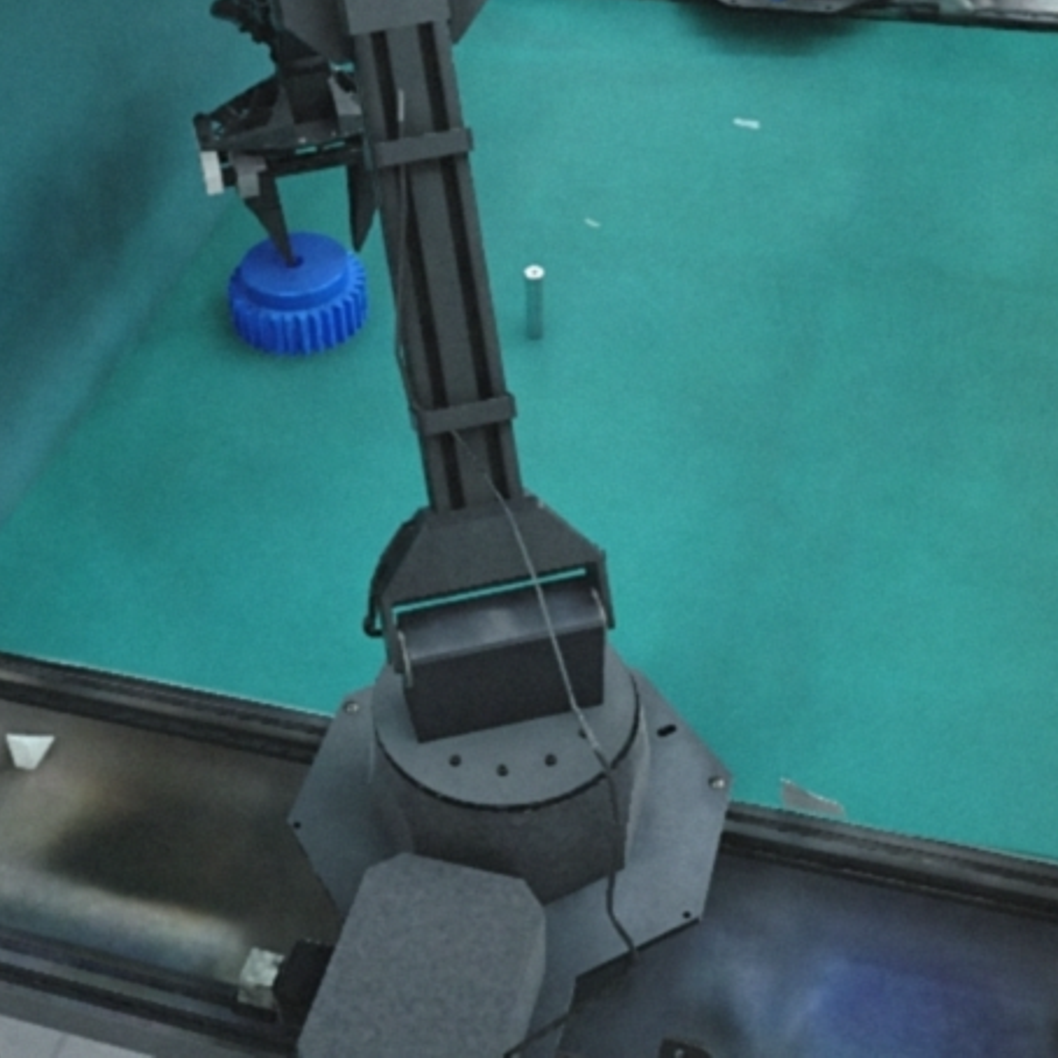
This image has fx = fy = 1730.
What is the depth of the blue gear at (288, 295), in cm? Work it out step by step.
Physical size ≈ 9.5 cm
Edge pixels: (231, 305), (365, 282)
Size in the image = √((365 - 231)² + (305 - 282)²) = 136 px
Depth = focal length · physical size / size in the image = 1730 · 9.5 / 136 = 120.8 cm
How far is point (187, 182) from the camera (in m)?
1.308
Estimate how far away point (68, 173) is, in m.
1.146
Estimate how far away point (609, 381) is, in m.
1.156
